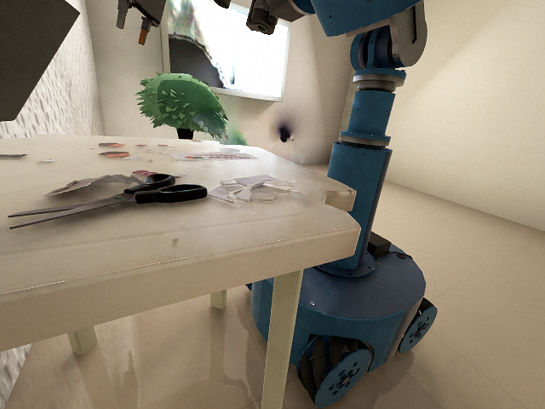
Question: Camera-to-printed sheet at x=248, y=157 range? Measure in centimetres. Round it.
Answer: 51cm

Question: Please tell me the depth of the black handled scissors at x=153, y=184 as seen from the camera. Measure in centimetres. Round it.
Answer: 25cm

Question: Would point x=171, y=194 be farther from the viewpoint than point x=298, y=372?
Answer: no

Question: If I drew a straight line from the printed sheet at x=248, y=157 to point x=330, y=329, how long would it be? Measure in centimetres. Round it.
Answer: 46cm

Question: Point x=150, y=1 is it farther from camera than point x=15, y=49?
Answer: yes

